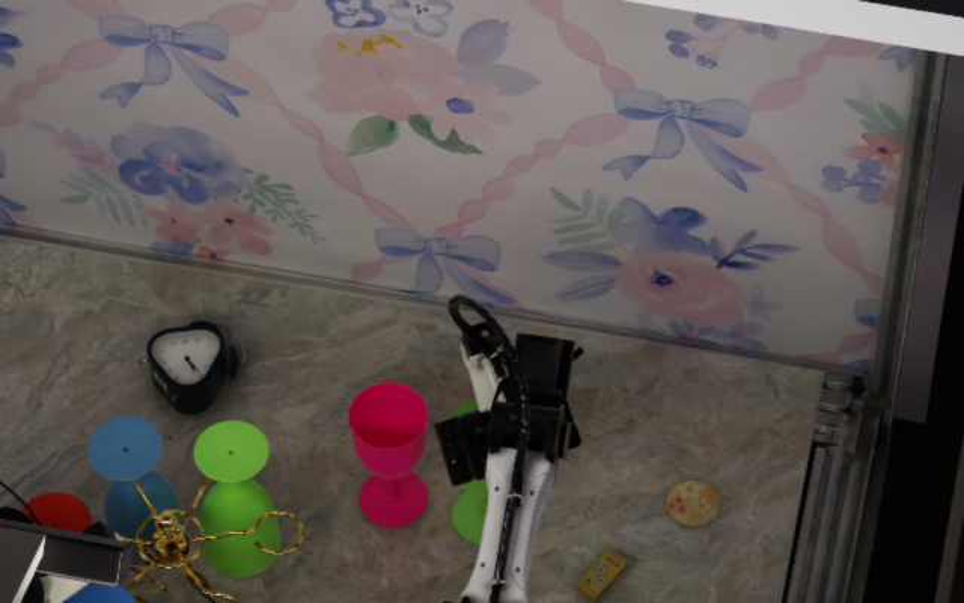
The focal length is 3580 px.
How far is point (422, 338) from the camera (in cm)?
400.7
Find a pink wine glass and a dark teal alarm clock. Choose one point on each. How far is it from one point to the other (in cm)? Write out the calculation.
Pink wine glass: pixel (389, 416), depth ≈ 381.8 cm
Dark teal alarm clock: pixel (195, 370), depth ≈ 393.0 cm
Gap across the image ≈ 22.1 cm
Depth gap = 393.0 − 381.8 = 11.2 cm
Straight-line distance = √(gap across the image² + depth gap²) = √(22.1² + 11.2²) = 24.8 cm
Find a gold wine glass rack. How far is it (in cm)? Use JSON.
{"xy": [164, 544], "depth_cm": 351.1}
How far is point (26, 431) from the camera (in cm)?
394.3
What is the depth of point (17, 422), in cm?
395.0
